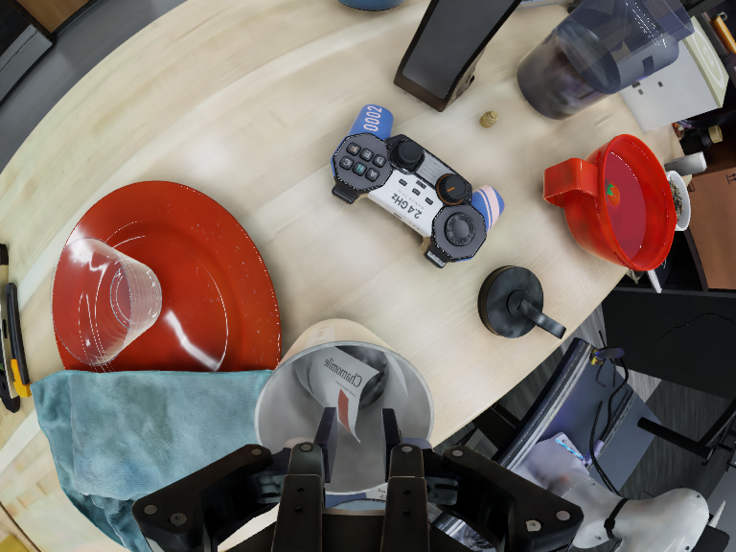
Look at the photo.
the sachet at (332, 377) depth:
0.213 m.
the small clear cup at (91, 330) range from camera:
0.191 m.
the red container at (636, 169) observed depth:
0.260 m.
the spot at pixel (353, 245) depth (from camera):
0.271 m.
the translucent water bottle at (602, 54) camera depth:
0.168 m.
